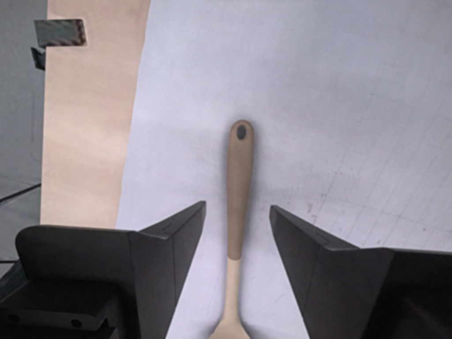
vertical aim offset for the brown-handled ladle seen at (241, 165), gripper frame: Up 2.8 centimetres.
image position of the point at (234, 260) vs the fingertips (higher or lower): Lower.
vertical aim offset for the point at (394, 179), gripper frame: Up 1.1 centimetres.
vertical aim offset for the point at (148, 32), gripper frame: Up 13.4 centimetres.
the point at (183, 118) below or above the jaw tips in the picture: Above.
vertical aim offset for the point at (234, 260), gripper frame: Down 6.5 centimetres.
